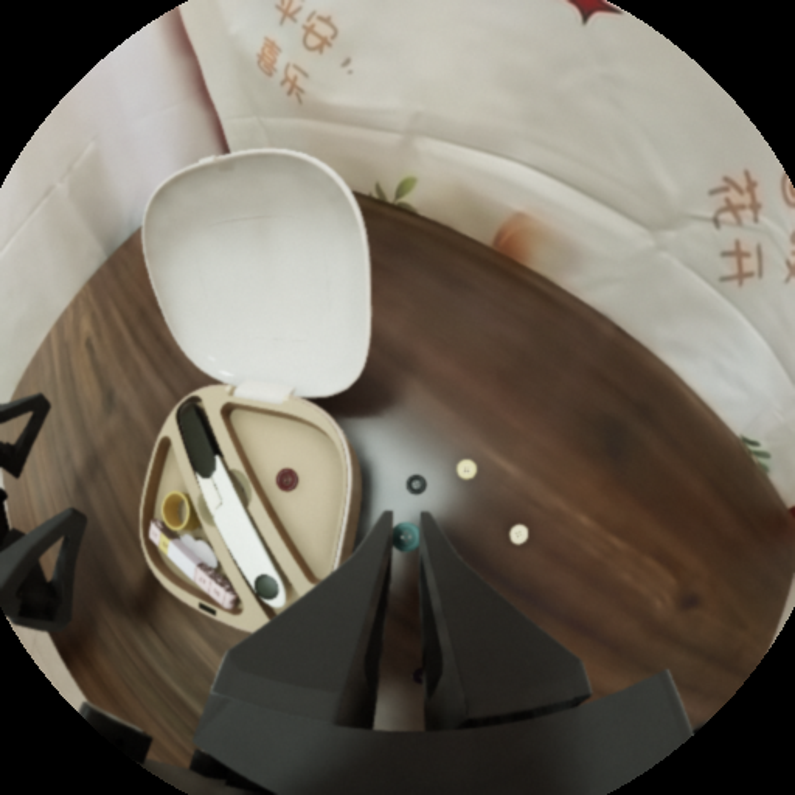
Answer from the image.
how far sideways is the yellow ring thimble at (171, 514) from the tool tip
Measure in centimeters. left 12.1 cm
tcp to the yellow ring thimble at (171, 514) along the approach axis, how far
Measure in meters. 0.008 m
